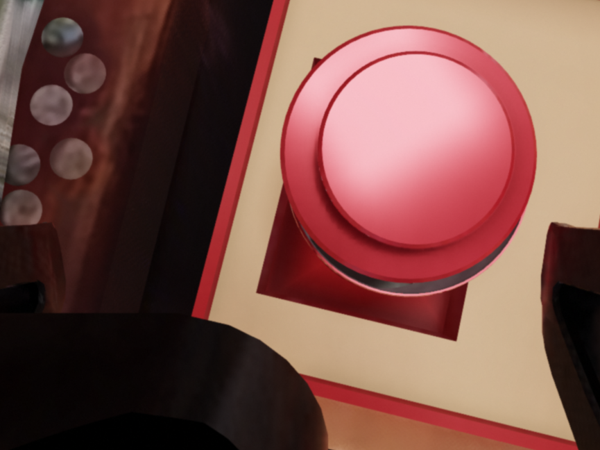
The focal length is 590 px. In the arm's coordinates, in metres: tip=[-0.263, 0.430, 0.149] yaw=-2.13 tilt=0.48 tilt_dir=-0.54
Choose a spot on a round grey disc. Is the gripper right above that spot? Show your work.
Round grey disc: at (51, 103)
Spot straight below the gripper: (322, 271)
Gap right in the picture: about -0.158 m
Gap up in the picture: about 0.096 m
Picture right, in the arm's axes = (cos(yaw), sin(yaw)) = (cos(-2.13), sin(-2.13)) = (-0.531, -0.848)
Picture up, in the arm's axes = (-sin(yaw), cos(yaw)) = (0.848, -0.531)
Move = gap right * picture right + gap up * picture up = -0.158 * (-0.531, -0.848) + 0.096 * (0.848, -0.531) = (0.165, 0.083) m
Target = tip + move = (-0.263, 0.430) + (0.165, 0.083) = (-0.098, 0.513) m
Distance to move = sqrt(0.165^2 + 0.083^2) = 0.185 m
Lined up (within 0.02 m)? 0.185 >= 0.02, so no
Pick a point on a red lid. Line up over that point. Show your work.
Red lid: at (388, 171)
Spot straight below the gripper: (322, 271)
Gap right in the picture: about 0.024 m
Gap up in the picture: about 0.033 m
Picture right, in the arm's axes = (cos(yaw), sin(yaw)) = (cos(-2.13), sin(-2.13)) = (-0.531, -0.848)
Picture up, in the arm's axes = (-sin(yaw), cos(yaw)) = (0.848, -0.531)
Move = gap right * picture right + gap up * picture up = 0.024 * (-0.531, -0.848) + 0.033 * (0.848, -0.531) = (0.015, -0.038) m
Target = tip + move = (-0.263, 0.430) + (0.015, -0.038) = (-0.248, 0.392) m
Distance to move = sqrt(0.015^2 + (-0.038)^2) = 0.041 m
Lined up before the move (within 0.02 m)? 0.041 >= 0.02, so no
